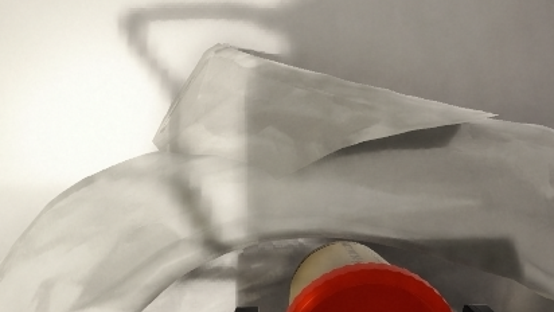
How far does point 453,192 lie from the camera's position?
135 mm

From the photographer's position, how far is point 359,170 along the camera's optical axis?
138mm

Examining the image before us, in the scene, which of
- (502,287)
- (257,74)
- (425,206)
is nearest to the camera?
(425,206)

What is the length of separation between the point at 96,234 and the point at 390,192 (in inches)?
3.10

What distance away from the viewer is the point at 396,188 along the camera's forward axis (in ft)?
0.445

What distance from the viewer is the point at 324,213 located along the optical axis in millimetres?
133

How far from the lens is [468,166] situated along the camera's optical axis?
13.9 cm

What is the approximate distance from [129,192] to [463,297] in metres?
0.125

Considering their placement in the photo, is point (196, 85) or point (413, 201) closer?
point (413, 201)

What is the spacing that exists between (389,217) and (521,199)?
34mm

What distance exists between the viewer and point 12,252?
15.8cm

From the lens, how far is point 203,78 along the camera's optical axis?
177 millimetres

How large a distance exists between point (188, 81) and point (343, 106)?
0.215 feet

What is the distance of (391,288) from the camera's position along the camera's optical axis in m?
0.148

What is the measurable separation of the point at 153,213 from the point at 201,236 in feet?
0.051

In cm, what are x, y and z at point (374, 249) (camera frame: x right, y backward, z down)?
(3.5, -19.2, 3.3)

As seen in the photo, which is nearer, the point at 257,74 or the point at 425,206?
the point at 425,206

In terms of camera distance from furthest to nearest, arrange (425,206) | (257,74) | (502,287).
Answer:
1. (502,287)
2. (257,74)
3. (425,206)

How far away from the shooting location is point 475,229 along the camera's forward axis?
131 millimetres

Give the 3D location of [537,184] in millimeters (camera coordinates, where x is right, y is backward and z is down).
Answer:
(67, -138, 7)

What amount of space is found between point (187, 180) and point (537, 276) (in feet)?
0.297

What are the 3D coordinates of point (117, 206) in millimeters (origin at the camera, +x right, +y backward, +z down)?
(-43, -147, 14)

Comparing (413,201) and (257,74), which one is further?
(257,74)
